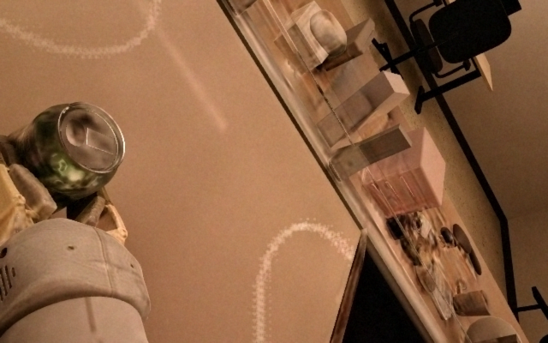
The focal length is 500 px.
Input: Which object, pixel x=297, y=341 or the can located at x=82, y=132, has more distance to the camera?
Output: pixel x=297, y=341
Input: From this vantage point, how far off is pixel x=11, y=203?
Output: ~30.7 centimeters
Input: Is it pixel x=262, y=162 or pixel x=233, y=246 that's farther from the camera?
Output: pixel x=262, y=162
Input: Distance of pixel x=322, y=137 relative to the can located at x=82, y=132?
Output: ~73.6 centimeters
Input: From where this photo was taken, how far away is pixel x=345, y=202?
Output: ~103.6 centimeters
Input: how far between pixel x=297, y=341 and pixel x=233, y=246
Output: ~16.3 centimeters
